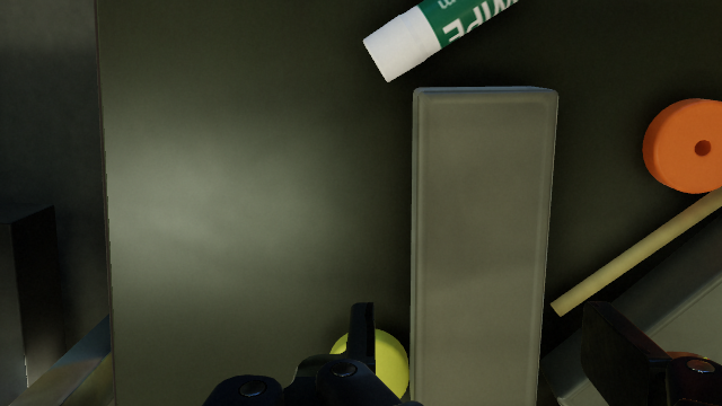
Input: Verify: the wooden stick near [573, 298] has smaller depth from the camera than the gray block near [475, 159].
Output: No.
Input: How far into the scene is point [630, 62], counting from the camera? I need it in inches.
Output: 8.0 inches.
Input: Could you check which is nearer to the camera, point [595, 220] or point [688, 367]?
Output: Point [688, 367].
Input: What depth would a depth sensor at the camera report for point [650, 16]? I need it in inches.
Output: 7.9 inches.
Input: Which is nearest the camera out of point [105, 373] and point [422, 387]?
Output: Point [422, 387].
